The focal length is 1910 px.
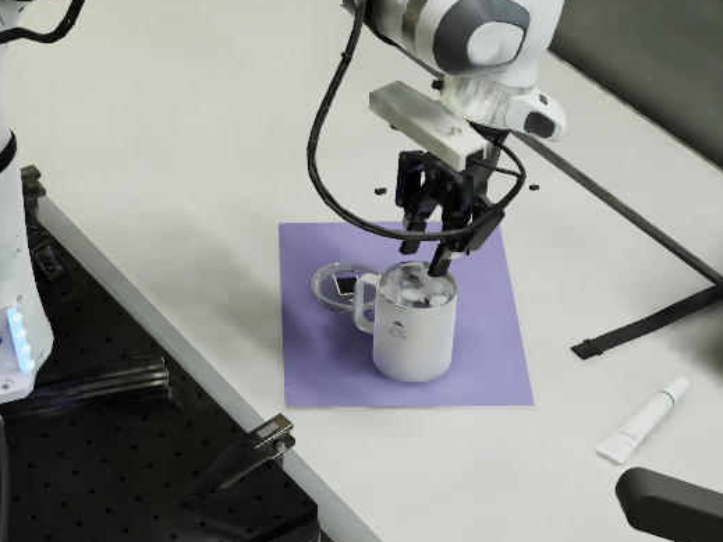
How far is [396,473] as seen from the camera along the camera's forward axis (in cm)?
191.0

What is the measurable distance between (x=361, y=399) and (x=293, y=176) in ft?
1.389

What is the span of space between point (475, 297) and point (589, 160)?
0.329 meters

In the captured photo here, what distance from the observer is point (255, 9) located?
2.653 metres

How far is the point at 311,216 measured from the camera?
88.94 inches

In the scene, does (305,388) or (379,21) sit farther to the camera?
(305,388)

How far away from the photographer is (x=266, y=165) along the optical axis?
2.343 metres

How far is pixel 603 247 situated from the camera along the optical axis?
2.233 m

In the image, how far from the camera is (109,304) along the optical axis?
1930 millimetres

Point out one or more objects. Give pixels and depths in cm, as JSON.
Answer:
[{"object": "white tube", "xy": [651, 414], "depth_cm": 196.6}, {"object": "white mug", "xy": [407, 354], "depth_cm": 199.4}]

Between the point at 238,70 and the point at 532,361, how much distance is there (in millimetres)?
681

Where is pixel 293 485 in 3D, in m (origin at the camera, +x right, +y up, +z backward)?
(-0.062, -0.194, -1.727)

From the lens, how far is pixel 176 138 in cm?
238.2

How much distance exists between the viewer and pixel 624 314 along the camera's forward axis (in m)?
2.132

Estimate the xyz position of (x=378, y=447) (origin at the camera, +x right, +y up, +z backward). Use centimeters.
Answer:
(1.7, -18.0, -193.8)

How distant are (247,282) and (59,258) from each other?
0.263 m

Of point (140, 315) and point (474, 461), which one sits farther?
point (140, 315)

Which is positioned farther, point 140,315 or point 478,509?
point 140,315
